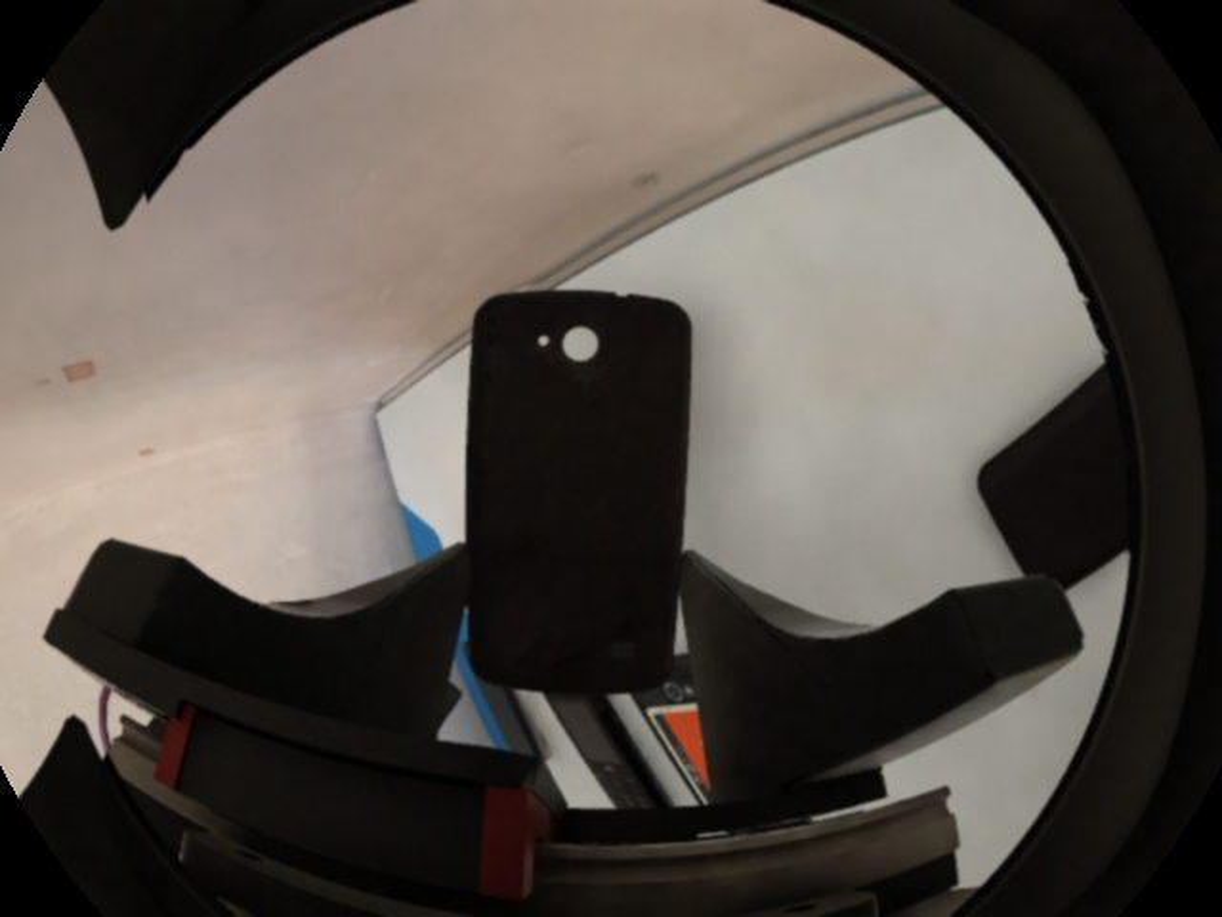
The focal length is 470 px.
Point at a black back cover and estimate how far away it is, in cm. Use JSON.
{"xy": [619, 434], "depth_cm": 14.9}
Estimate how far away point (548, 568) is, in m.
0.150
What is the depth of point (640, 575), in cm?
15.1
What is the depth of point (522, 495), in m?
0.149
